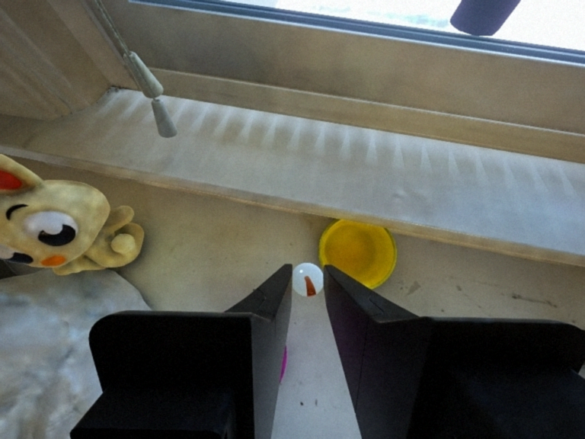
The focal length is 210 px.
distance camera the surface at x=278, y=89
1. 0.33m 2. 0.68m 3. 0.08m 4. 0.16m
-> 4.
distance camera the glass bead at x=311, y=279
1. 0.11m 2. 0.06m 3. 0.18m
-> 1.
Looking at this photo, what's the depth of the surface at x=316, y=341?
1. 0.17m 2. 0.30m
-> 1.
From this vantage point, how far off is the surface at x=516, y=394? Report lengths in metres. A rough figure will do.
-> 0.03m.
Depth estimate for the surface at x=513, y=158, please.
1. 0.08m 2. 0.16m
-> 2.
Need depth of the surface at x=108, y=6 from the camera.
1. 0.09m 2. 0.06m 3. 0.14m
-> 3.
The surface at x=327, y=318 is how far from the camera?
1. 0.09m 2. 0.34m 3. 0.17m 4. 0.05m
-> 3.
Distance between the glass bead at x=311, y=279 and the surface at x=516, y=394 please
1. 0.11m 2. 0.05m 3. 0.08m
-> 3.
